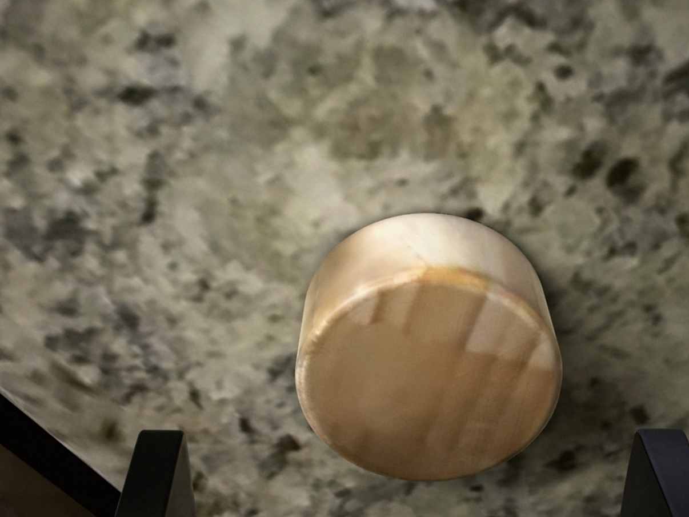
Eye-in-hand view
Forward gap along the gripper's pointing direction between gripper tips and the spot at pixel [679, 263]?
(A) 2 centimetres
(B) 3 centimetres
B

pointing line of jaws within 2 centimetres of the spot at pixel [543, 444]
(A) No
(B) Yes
A

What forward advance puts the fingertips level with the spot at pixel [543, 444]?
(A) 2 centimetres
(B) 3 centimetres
B

